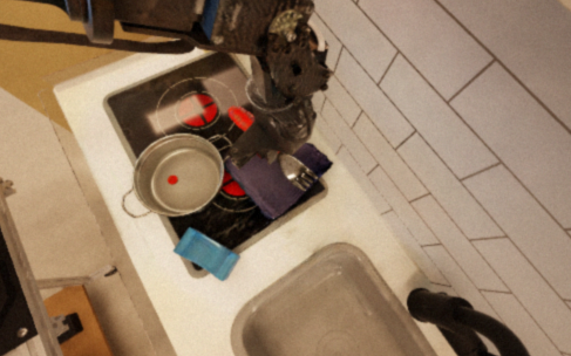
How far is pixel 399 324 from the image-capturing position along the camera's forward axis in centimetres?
29.2

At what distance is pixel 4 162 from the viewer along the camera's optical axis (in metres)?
1.022

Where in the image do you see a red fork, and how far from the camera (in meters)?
(286, 161), 0.284 meters

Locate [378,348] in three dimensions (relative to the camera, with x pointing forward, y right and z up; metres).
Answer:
(0.332, 0.126, -0.228)

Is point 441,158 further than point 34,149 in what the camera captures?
No

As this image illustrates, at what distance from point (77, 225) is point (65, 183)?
181 mm

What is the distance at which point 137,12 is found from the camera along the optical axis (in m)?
0.094

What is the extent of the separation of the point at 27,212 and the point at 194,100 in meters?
1.039

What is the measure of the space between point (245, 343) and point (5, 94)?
4.921 feet

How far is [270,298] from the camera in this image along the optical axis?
283 mm

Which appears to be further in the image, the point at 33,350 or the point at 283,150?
the point at 33,350

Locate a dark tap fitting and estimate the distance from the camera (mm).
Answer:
(481, 354), 228 mm

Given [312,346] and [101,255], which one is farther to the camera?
[101,255]

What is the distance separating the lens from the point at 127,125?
1.126 feet

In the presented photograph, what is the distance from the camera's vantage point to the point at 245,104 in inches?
14.25

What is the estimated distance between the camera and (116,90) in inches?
14.13

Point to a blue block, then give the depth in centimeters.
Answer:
(208,258), 27.8 centimeters

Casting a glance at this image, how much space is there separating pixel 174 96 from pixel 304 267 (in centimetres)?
28.9

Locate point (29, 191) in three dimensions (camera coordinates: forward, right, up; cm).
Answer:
(99.1, -95.1, -5.1)

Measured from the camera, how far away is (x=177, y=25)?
4.11 inches

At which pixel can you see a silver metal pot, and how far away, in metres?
(176, 200), 0.313 metres
